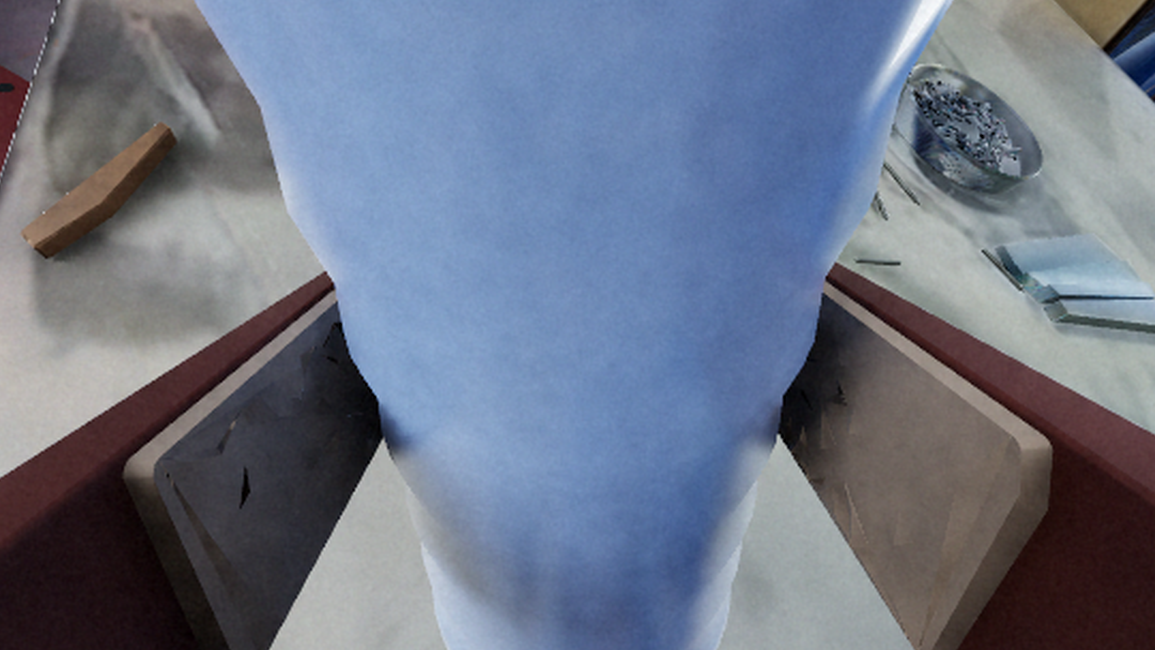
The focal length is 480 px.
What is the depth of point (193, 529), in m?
0.03
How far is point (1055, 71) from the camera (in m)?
0.53
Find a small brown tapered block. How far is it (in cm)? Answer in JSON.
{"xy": [99, 189], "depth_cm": 17.9}
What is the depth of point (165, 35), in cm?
22.9
